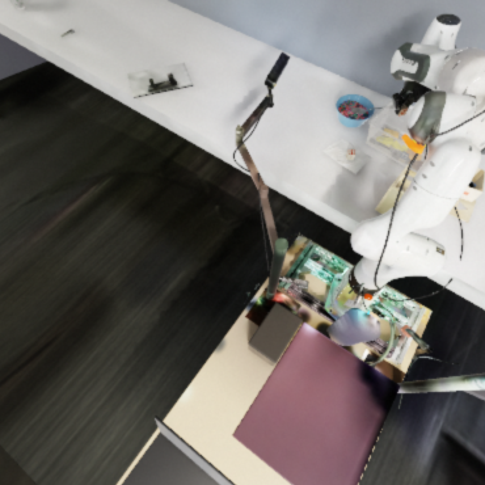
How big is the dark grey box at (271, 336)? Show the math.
True span ~ 18.4 cm
Opposite edges: (259, 356), (290, 310)
Apparent span = sqrt((290 - 259)**2 + (356 - 310)**2) = 55 px
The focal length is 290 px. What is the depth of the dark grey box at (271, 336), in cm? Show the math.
Distance from the camera = focal length * true span / apparent span = 290 * 18.4 / 55 = 97.0 cm
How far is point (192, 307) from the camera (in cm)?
208.1
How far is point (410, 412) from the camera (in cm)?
182.9
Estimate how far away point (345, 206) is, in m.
1.19
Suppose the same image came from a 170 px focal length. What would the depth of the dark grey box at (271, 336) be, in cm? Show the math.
Distance from the camera = focal length * true span / apparent span = 170 * 18.4 / 55 = 56.9 cm
